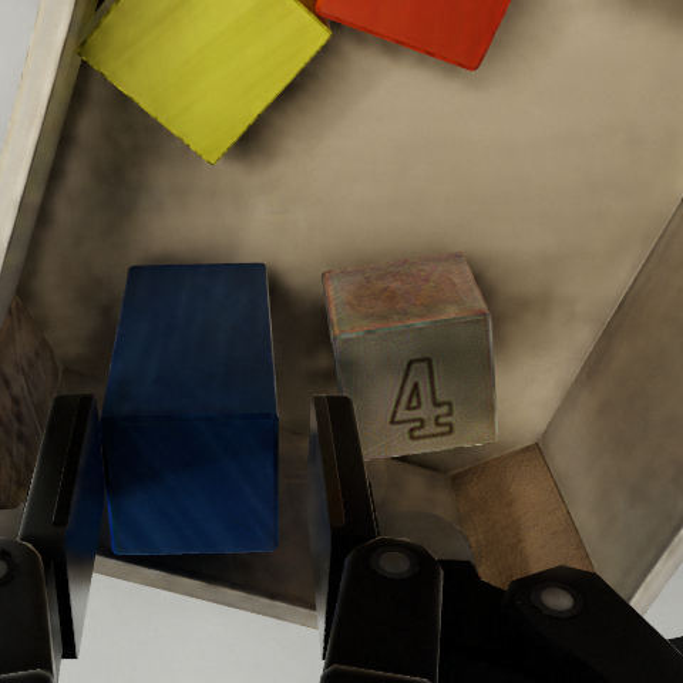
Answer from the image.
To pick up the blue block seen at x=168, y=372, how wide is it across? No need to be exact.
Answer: around 1 inch
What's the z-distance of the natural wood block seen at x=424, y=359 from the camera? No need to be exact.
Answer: around 8 inches
